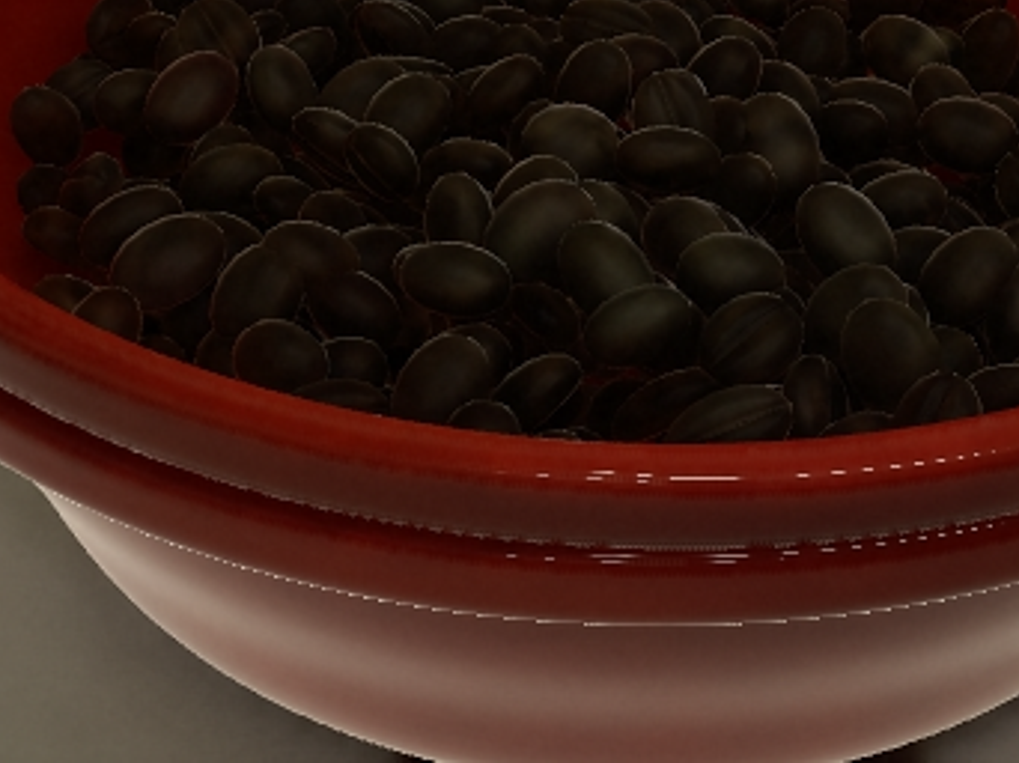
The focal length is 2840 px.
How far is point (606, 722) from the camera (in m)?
0.235
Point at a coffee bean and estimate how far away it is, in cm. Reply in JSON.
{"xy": [150, 272], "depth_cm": 26.3}
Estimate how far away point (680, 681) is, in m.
0.226
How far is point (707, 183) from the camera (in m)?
0.271
